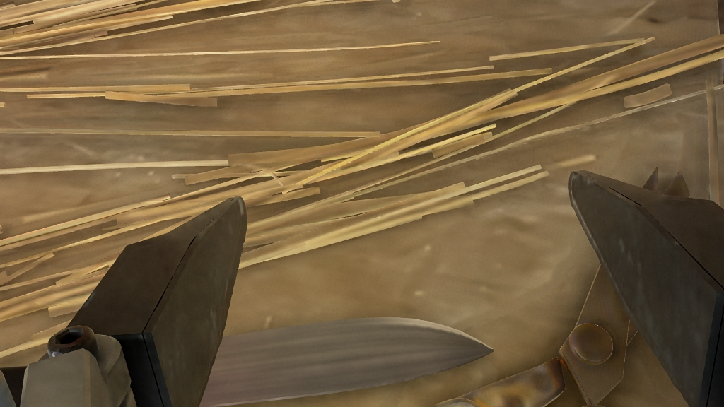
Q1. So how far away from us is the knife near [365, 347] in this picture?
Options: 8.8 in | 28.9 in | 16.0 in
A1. 8.8 in

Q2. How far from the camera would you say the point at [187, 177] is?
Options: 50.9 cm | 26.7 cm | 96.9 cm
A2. 26.7 cm

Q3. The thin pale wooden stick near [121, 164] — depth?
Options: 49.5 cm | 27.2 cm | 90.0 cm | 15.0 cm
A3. 27.2 cm

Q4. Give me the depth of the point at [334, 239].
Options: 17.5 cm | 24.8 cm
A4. 24.8 cm

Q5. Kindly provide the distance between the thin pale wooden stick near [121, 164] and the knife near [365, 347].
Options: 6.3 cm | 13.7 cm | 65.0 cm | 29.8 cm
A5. 13.7 cm

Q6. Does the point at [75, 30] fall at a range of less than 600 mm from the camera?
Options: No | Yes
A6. Yes

